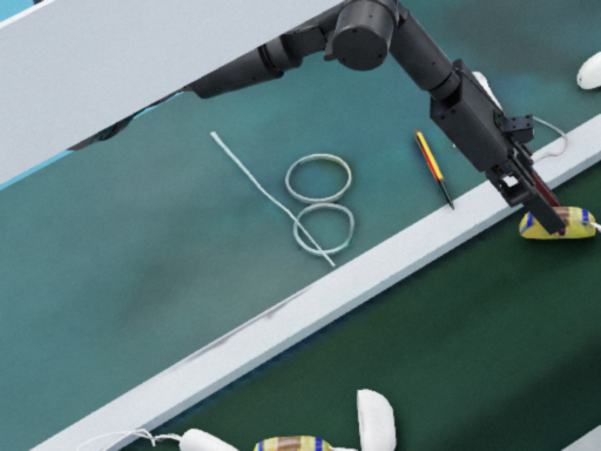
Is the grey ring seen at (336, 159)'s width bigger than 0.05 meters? yes
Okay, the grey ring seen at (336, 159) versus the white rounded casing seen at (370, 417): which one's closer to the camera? the white rounded casing
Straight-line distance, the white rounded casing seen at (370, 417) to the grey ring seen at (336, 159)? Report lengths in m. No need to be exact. 0.4 meters
